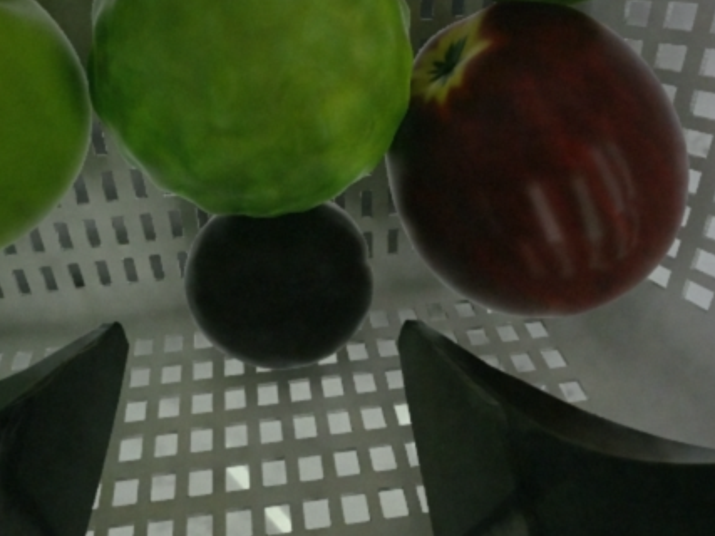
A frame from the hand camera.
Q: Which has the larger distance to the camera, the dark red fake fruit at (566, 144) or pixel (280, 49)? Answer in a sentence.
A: The dark red fake fruit at (566, 144) is farther.
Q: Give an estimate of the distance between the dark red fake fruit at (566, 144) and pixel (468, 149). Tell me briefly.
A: About 2.0 cm apart.
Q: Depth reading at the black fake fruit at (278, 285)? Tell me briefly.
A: 14.9 cm, roughly.
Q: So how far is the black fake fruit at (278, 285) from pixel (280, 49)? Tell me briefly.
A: 6.5 cm or so.
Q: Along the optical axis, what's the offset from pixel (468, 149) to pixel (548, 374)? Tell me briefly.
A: By about 5.8 cm.
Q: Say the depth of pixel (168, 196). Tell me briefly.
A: Depth: 18.2 cm.
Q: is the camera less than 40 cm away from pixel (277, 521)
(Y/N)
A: Y
